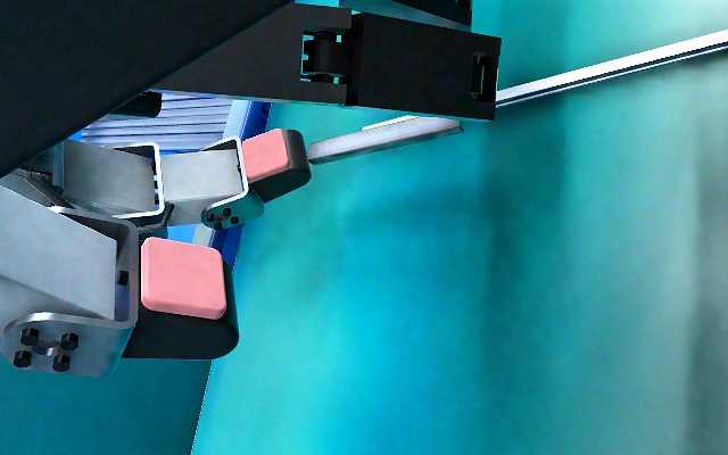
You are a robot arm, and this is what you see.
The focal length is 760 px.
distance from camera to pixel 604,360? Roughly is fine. Roughly 0.27 m from the viewpoint.
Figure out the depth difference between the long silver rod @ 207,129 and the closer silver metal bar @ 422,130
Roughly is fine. It's 0.38 m farther away.
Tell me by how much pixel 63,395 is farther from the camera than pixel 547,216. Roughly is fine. That's about 1.29 m.
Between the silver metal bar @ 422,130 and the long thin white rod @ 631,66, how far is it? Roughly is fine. Looks like 0.09 m.
